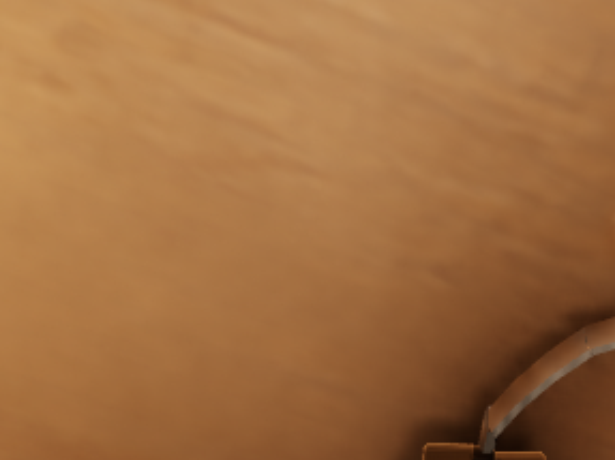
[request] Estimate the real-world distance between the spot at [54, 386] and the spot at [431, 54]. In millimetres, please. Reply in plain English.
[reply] Around 50 mm.
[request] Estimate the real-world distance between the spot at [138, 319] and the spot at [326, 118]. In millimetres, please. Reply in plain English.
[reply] Around 28 mm.
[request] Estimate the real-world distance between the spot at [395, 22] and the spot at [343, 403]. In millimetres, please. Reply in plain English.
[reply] Around 39 mm.
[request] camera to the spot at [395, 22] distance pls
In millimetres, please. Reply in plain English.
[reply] Somewhere near 96 mm.
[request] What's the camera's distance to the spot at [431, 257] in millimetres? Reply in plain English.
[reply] That's 106 mm.
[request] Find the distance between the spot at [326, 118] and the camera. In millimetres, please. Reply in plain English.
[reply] About 101 mm from the camera.
